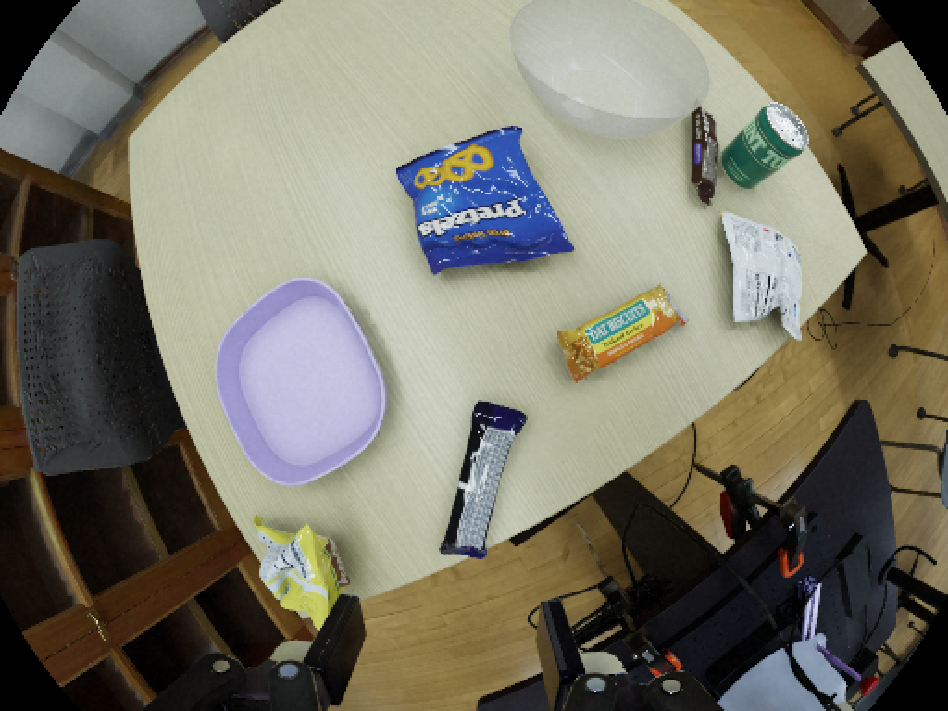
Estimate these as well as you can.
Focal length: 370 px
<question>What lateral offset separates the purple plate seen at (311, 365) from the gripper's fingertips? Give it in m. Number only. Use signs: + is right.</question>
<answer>-0.153</answer>
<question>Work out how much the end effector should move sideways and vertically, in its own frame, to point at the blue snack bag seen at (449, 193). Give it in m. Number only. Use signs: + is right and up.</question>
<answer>(-0.013, +0.228)</answer>
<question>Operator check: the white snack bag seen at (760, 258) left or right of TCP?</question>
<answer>right</answer>
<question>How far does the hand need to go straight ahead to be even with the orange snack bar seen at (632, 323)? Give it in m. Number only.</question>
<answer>0.184</answer>
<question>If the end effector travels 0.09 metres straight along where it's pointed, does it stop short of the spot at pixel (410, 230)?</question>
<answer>Yes.</answer>
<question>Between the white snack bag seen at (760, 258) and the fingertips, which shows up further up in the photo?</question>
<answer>The white snack bag seen at (760, 258).</answer>
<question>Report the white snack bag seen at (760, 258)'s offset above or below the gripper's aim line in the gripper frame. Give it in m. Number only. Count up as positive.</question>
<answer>+0.186</answer>
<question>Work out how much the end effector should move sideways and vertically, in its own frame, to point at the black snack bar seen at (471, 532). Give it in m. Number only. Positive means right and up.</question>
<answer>(+0.006, -0.072)</answer>
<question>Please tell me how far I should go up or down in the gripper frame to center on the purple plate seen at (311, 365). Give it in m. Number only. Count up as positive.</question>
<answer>+0.079</answer>
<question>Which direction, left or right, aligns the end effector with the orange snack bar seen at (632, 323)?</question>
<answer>right</answer>
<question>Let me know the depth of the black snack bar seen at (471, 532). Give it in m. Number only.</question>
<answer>0.308</answer>
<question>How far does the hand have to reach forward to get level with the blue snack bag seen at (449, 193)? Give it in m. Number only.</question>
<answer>0.184</answer>
